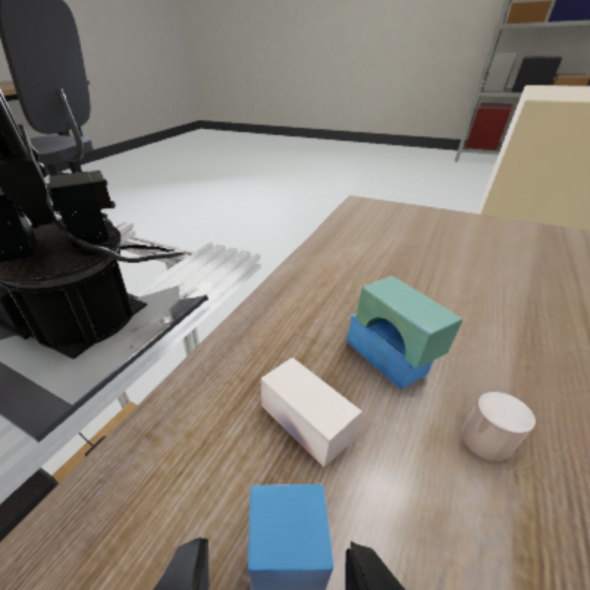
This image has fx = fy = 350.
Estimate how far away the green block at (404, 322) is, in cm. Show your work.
Physical size ≈ 6.8 cm
Edge pixels: (360, 295), (448, 349)
Size in pixels = sqrt((448 - 360)^2 + (349 - 295)^2) = 103 px
Distance from the camera = focal length * physical size / size in pixels = 350 * 6.8 / 103 = 23.1 cm
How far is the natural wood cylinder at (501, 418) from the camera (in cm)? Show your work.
Physical size ≈ 4.1 cm
Edge pixels: (478, 454), (516, 397)
Size in pixels = sqrt((516 - 478)^2 + (454 - 397)^2) = 69 px
Distance from the camera = focal length * physical size / size in pixels = 350 * 4.1 / 69 = 20.8 cm
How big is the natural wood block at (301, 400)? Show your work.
Physical size ≈ 6.6 cm
Edge pixels: (271, 371), (348, 444)
Size in pixels = sqrt((348 - 271)^2 + (444 - 371)^2) = 106 px
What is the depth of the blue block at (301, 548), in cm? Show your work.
Physical size ≈ 2.9 cm
Edge pixels: (248, 548), (331, 548)
Size in pixels = 331 - 248 = 83 px
Distance from the camera = focal length * physical size / size in pixels = 350 * 2.9 / 83 = 12.2 cm
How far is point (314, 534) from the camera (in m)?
0.12
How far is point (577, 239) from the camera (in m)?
0.42
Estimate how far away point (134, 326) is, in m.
0.32
